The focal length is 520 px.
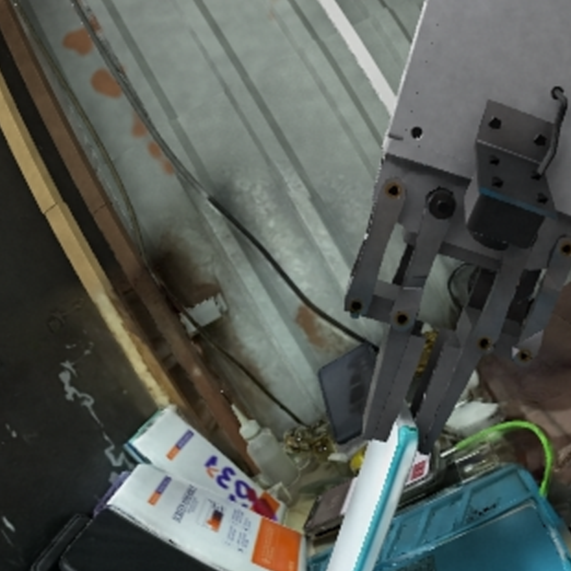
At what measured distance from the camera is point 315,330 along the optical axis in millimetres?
706

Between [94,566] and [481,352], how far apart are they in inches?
10.33

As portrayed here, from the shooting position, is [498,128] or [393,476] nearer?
[498,128]

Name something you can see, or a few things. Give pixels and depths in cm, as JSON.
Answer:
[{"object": "screen packet", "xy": [212, 540], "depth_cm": 34.9}]

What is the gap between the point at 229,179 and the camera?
2.279 ft

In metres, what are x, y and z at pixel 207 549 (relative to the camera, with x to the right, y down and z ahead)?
(-0.059, 0.187, 0.339)

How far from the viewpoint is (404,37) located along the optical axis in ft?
2.156

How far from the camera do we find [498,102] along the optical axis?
0.173m

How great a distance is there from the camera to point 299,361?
27.42 inches

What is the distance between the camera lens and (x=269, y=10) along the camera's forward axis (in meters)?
0.683

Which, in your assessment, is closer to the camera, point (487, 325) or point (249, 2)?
point (487, 325)

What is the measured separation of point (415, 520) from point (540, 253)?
264 millimetres

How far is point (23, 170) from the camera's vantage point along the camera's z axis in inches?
19.82

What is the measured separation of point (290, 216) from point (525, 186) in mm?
545

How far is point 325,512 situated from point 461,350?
28.8 cm

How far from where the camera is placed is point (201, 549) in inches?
13.30

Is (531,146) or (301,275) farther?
(301,275)

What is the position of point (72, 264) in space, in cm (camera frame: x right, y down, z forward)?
(-21.9, -2.6, 51.3)
